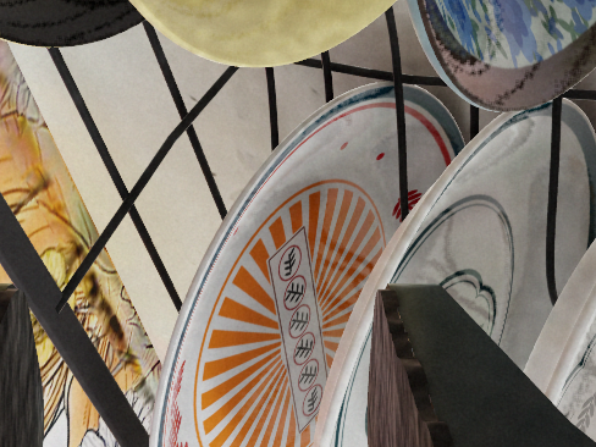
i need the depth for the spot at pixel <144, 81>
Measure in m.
0.483 meters
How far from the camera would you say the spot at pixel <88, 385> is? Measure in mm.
364 millimeters
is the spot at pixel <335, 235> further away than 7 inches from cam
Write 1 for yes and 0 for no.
1
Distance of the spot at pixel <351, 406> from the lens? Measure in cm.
33.6 centimeters
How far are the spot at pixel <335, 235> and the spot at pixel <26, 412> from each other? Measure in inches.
12.0 inches
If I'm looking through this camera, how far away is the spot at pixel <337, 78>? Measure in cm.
43.1 centimeters
